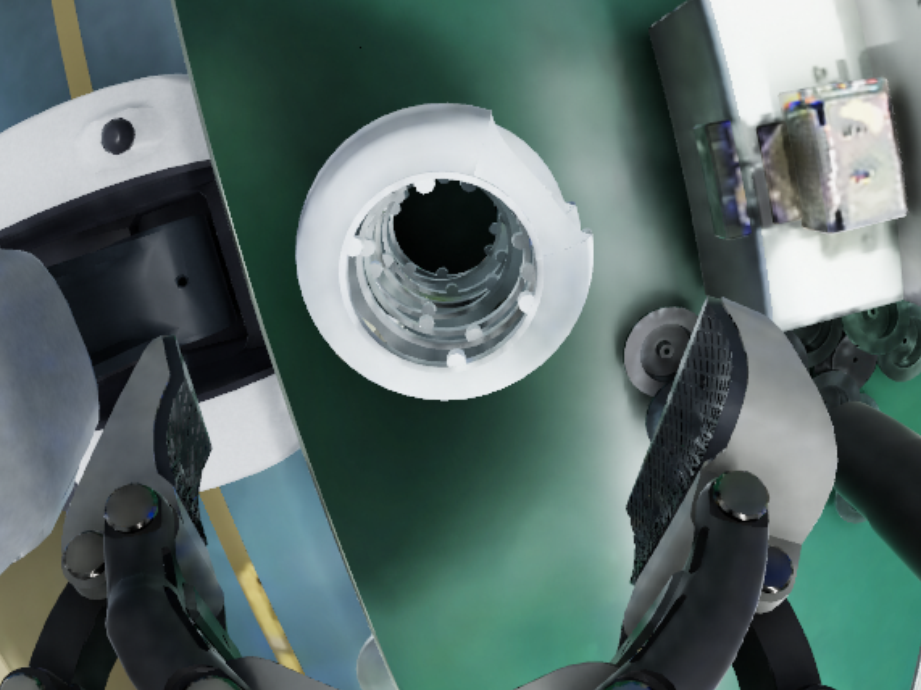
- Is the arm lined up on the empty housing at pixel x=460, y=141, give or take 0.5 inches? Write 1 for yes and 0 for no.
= 0
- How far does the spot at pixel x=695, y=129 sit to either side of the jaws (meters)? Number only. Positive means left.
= -0.090
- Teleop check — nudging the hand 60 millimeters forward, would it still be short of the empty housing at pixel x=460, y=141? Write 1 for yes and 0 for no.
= 0
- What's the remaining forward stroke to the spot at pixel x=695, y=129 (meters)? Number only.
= 0.102
